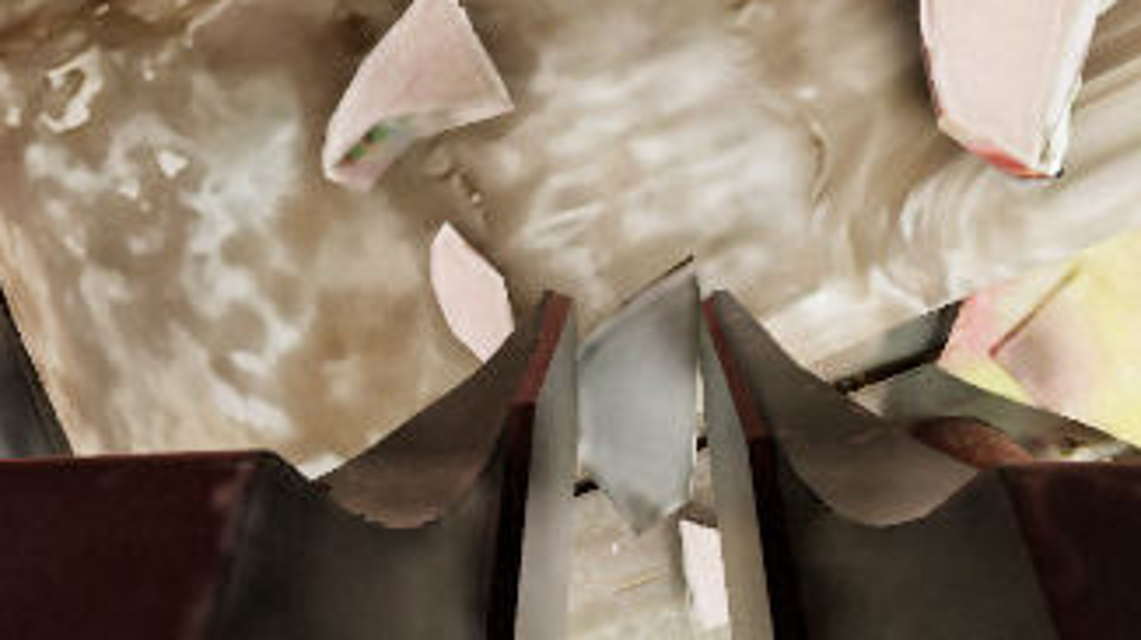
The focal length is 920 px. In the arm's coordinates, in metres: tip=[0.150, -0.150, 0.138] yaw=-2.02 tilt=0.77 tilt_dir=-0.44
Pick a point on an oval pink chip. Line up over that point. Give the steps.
Oval pink chip: at (488, 313)
Spot straight below the gripper: (633, 249)
Error right in the picture ≈ -0.028 m
Error up in the picture ≈ -0.011 m
Picture right, in the arm's axes = (cos(yaw), sin(yaw)) = (cos(-2.02), sin(-2.02)) = (-0.434, -0.901)
Picture up, in the arm's axes = (-sin(yaw), cos(yaw)) = (0.901, -0.434)
Move = error right · picture right + error up · picture up = -0.028 · (-0.434, -0.901) + (-0.011) · (0.901, -0.434) = (0.002, 0.030) m
Goal = tip + move = (0.150, -0.150) + (0.002, 0.030) = (0.152, -0.120) m
Distance to move = √(0.002² + 0.030²) = 0.030 m
Already lined up (within 0.02 m)? 0.030 ≥ 0.02, so no
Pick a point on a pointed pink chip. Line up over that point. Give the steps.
Pointed pink chip: at (421, 64)
Spot straight below the gripper: (633, 249)
Error right in the picture ≈ -0.037 m
Error up in the picture ≈ 0.036 m
Picture right, in the arm's axes = (cos(yaw), sin(yaw)) = (cos(-2.02), sin(-2.02)) = (-0.434, -0.901)
Picture up, in the arm's axes = (-sin(yaw), cos(yaw)) = (0.901, -0.434)
Move = error right · picture right + error up · picture up = -0.037 · (-0.434, -0.901) + 0.036 · (0.901, -0.434) = (0.048, 0.018) m
Goal = tip + move = (0.150, -0.150) + (0.048, 0.018) = (0.198, -0.132) m
Distance to move = √(0.048² + 0.018²) = 0.051 m
Already lined up (within 0.02 m)? 0.051 ≥ 0.02, so no
